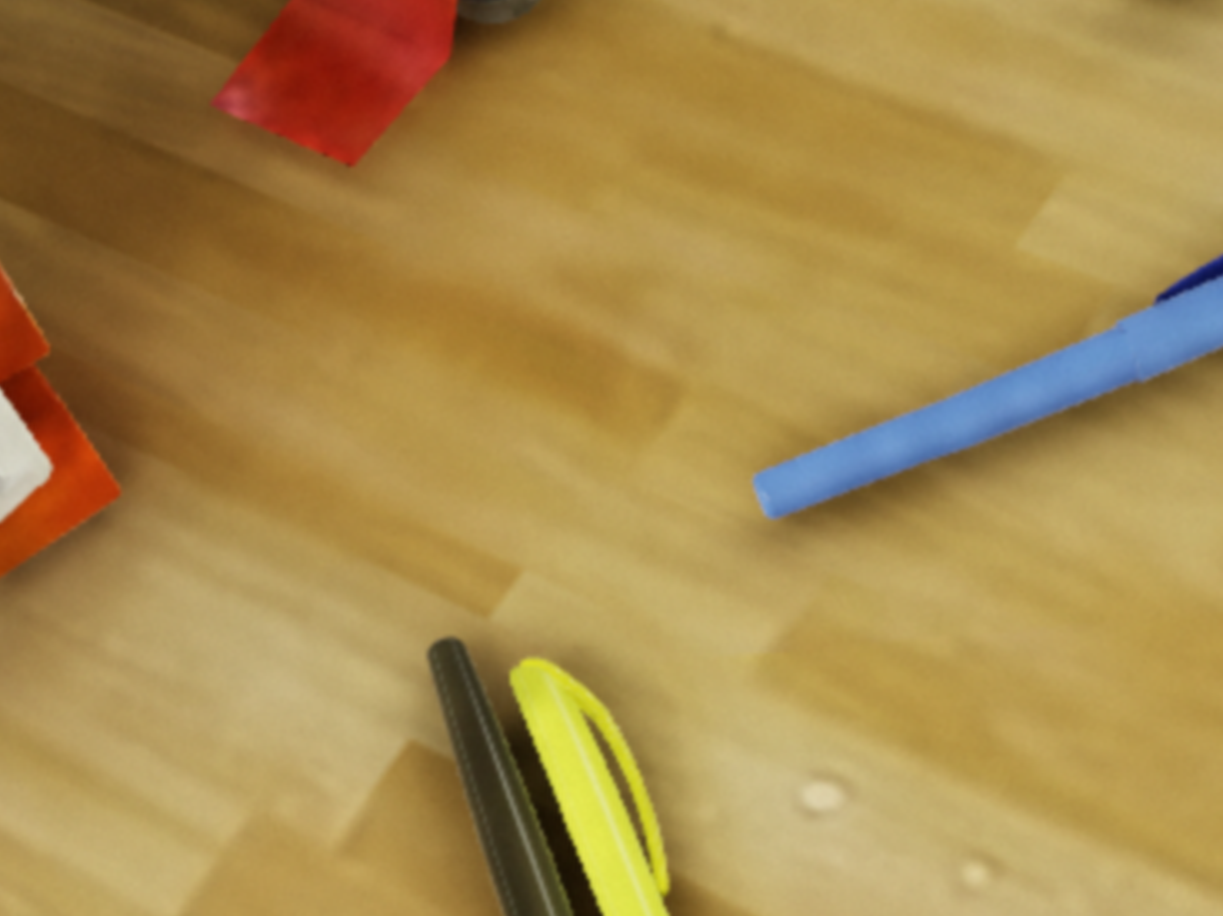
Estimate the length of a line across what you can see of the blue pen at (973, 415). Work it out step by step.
Real size ≈ 7.5 cm
Endpoints: (760, 503), (1132, 350)
Size in pixels = √((1132 - 760)² + (503 - 350)²) = 402 px
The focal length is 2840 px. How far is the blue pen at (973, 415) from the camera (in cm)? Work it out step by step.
Depth = focal length · real size / size in pixels = 2840 · 7.5 / 402 = 53.0 cm
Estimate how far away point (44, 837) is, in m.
0.54
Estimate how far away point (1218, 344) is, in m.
0.54
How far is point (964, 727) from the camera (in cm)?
51.1
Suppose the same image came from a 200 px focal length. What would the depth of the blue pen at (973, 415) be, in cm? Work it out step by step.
Depth = focal length · real size / size in pixels = 200 · 7.5 / 402 = 3.7 cm
